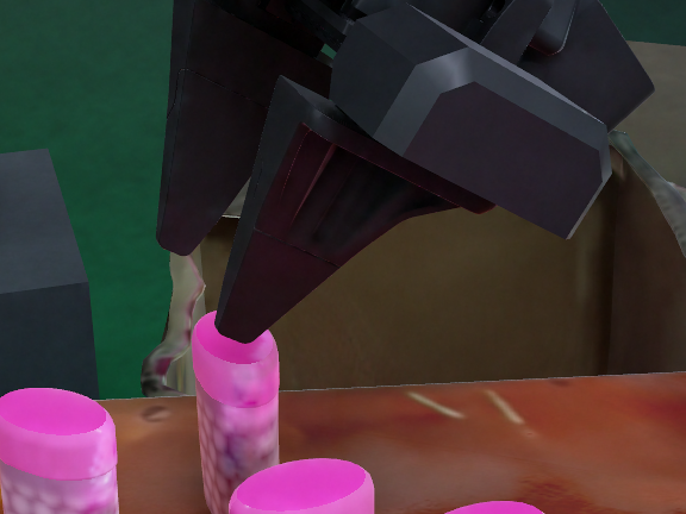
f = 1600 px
Figure out whether point (x=379, y=214) or point (x=641, y=185) is nearer the camera.
Options: point (x=379, y=214) | point (x=641, y=185)
=> point (x=379, y=214)
Camera-to-point (x=257, y=296) range?
Options: 0.73 m | 0.42 m | 1.27 m
=> 0.42 m
distance camera point (x=108, y=494)
Options: 0.65 m | 0.43 m
=> 0.43 m
What's the depth to point (x=211, y=390)?
Options: 0.46 m | 0.23 m
=> 0.46 m
